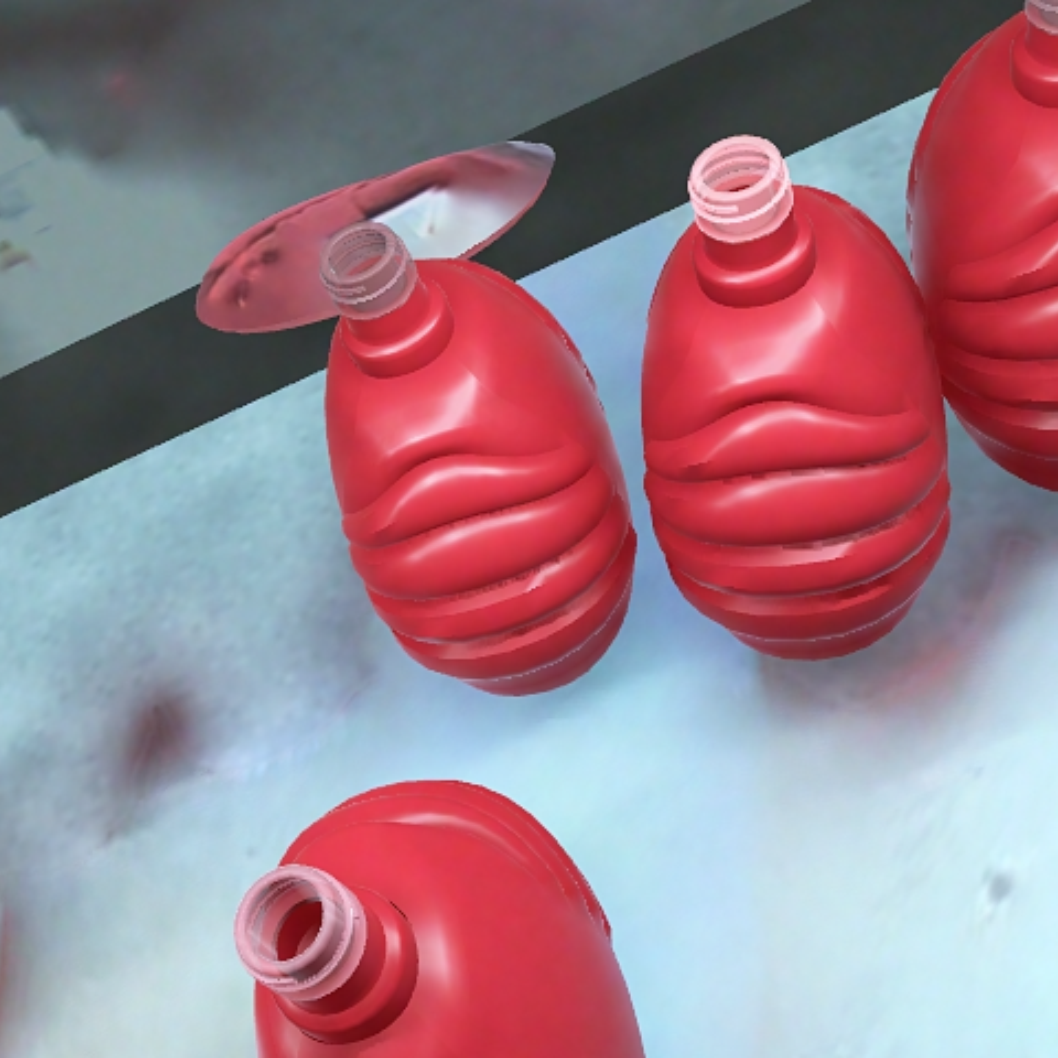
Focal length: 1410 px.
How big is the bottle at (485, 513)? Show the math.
True size: about 13.5 cm
Opposite edges: (434, 258), (522, 696)
Size in pixels = sqrt((522 - 434)^2 + (696 - 258)^2) = 447 px
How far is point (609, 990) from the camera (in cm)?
33.9
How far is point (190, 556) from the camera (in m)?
0.545
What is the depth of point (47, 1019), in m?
0.459
